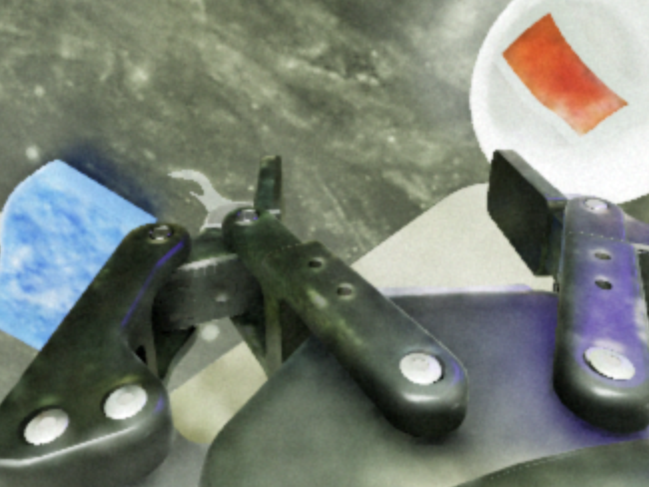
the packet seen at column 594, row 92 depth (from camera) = 10.7 inches
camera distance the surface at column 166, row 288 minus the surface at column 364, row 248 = -8.6 inches
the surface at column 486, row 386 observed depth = 3.3 inches
